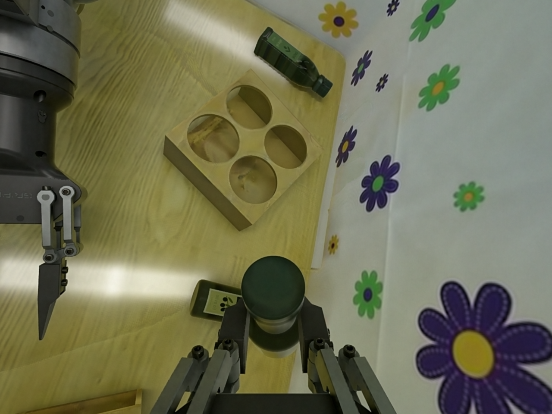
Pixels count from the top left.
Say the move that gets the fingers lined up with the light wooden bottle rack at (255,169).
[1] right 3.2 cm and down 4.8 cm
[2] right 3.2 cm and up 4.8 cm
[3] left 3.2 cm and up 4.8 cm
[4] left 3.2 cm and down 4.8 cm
[3] left 3.2 cm and up 4.8 cm
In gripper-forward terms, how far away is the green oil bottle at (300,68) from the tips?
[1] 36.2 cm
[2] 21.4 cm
[1] 36.2 cm
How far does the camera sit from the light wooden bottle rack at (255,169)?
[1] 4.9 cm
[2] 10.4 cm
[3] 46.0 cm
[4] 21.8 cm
[3] 46.0 cm
